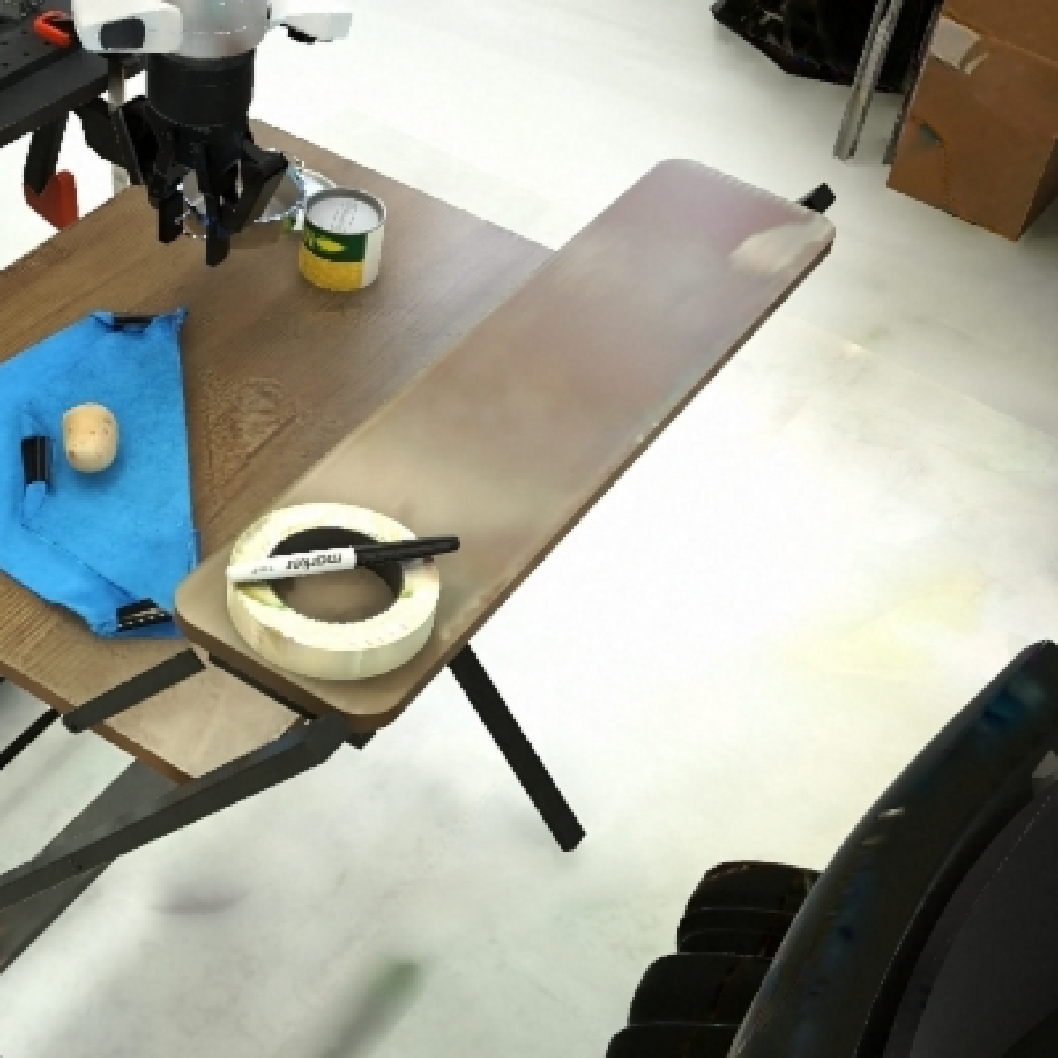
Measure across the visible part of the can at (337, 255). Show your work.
Real size ≈ 6.2 cm
Edge pixels: (299, 252), (378, 260)
Size in the image = √((378 - 299)² + (260 - 252)²) = 79 px
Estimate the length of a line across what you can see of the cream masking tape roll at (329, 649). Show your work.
Real size ≈ 10.7 cm
Edge pixels: (241, 635), (436, 612)
Size in the image = √((436 - 241)² + (635 - 612)²) = 196 px
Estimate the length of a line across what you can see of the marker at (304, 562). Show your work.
Real size ≈ 7.1 cm
Edge pixels: (227, 574), (354, 556)
Size in the image = √((354 - 227)² + (574 - 556)²) = 128 px
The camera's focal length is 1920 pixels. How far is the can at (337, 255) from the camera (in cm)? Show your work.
Depth = focal length × real size / size in the image = 1920 × 6.2 / 79 = 150.7 cm
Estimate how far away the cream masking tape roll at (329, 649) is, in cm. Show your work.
Depth = focal length × real size / size in the image = 1920 × 10.7 / 196 = 104.8 cm
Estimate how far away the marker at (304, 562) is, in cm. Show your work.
Depth = focal length × real size / size in the image = 1920 × 7.1 / 128 = 106.5 cm
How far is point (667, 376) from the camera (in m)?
1.26
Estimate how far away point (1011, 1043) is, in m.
1.20
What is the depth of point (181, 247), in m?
1.53
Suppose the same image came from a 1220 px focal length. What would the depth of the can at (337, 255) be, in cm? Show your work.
Depth = focal length × real size / size in the image = 1220 × 6.2 / 79 = 95.7 cm
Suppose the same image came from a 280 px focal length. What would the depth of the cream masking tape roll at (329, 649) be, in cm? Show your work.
Depth = focal length × real size / size in the image = 280 × 10.7 / 196 = 15.3 cm
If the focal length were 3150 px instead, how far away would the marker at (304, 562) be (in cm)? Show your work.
Depth = focal length × real size / size in the image = 3150 × 7.1 / 128 = 174.7 cm
